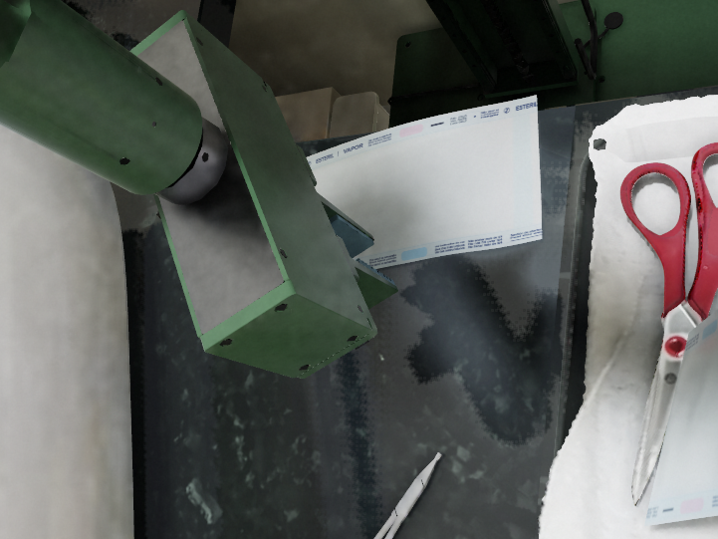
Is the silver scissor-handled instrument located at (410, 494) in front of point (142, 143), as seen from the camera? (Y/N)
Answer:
N
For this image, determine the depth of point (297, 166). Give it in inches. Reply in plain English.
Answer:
I'd estimate 14.0 inches.
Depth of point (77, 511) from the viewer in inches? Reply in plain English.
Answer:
Roughly 16.4 inches.
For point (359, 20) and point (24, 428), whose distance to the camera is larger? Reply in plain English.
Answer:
Point (359, 20), it's more distant.
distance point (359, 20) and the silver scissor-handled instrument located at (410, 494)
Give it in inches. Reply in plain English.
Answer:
Roughly 41.0 inches in a straight line.
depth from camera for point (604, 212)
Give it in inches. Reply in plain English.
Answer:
17.4 inches or so.
